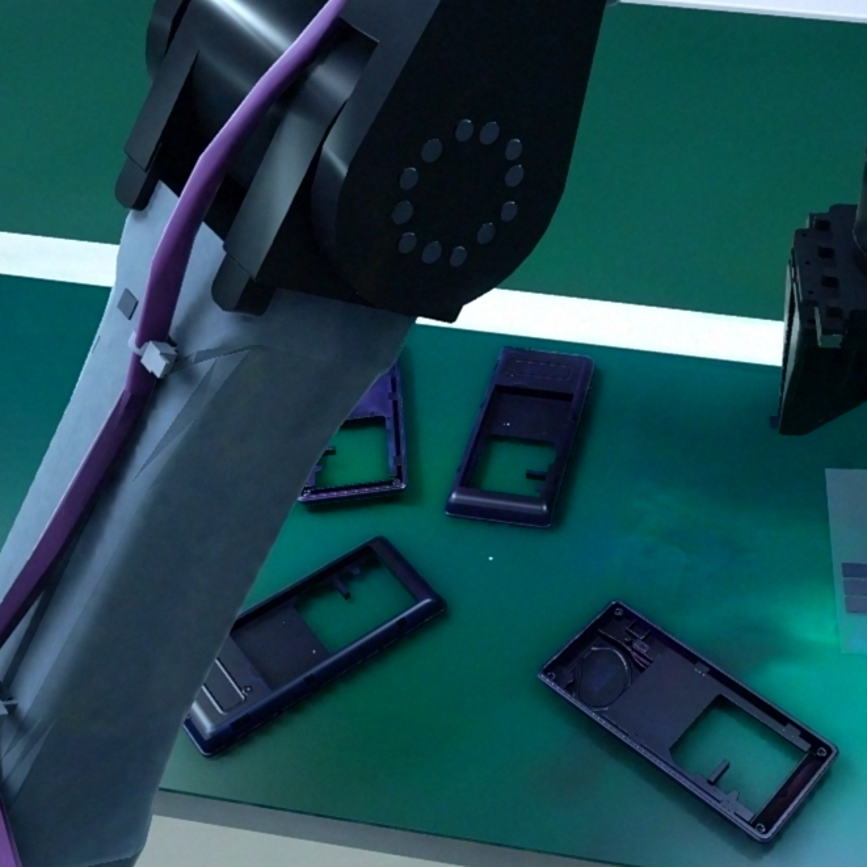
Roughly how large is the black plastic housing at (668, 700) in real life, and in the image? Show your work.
True span ≈ 12.5 cm
Opposite edges: (576, 632), (803, 800)
Apparent span = √((803 - 576)² + (800 - 632)²) = 282 px
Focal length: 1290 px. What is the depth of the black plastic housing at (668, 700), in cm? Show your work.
Distance from the camera = focal length · true span / apparent span = 1290 · 12.5 / 282 = 57.2 cm
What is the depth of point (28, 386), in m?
0.721
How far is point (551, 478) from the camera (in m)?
0.658
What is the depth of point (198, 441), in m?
0.305
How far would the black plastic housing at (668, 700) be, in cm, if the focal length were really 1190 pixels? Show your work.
Distance from the camera = focal length · true span / apparent span = 1190 · 12.5 / 282 = 52.7 cm
